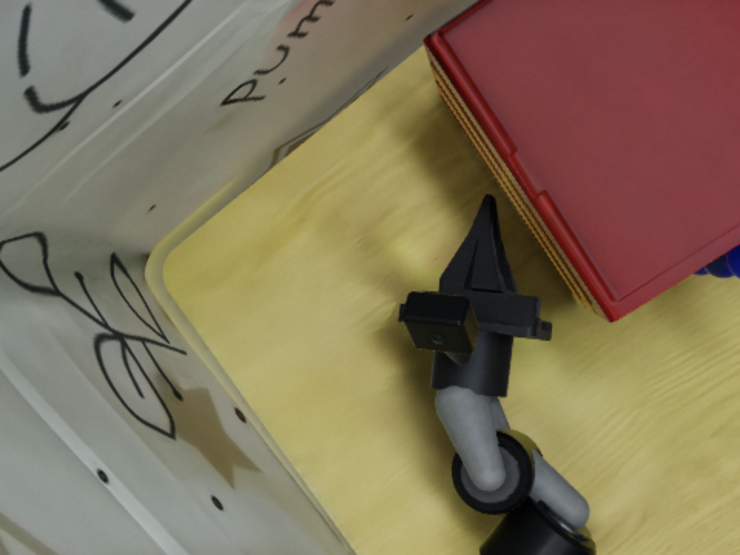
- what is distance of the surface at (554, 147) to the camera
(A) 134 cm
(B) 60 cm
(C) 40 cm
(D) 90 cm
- (B) 60 cm
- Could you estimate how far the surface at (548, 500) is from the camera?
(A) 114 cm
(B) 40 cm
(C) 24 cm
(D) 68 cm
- (D) 68 cm
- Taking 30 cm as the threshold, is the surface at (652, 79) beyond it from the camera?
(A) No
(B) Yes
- (B) Yes
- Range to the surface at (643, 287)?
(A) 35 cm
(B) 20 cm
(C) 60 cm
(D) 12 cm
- (C) 60 cm
